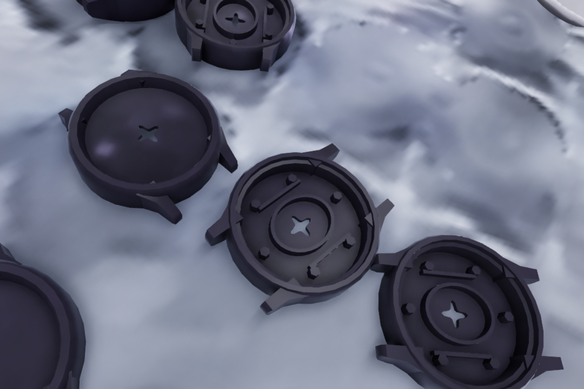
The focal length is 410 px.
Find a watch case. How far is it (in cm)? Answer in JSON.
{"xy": [349, 219], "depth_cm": 13.5}
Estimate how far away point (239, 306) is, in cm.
11.9
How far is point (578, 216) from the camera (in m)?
0.155
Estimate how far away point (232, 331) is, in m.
0.116
